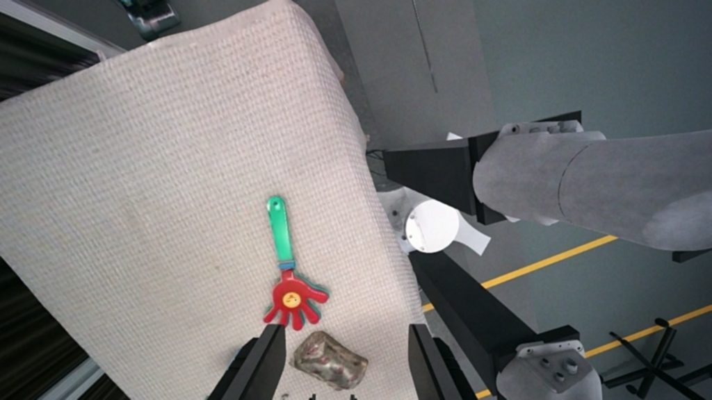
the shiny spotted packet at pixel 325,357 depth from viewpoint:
423 millimeters
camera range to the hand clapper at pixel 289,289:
400 millimeters
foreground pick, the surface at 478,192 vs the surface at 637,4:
The surface at 478,192
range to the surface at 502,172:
340 millimeters
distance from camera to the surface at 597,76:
1106 millimeters
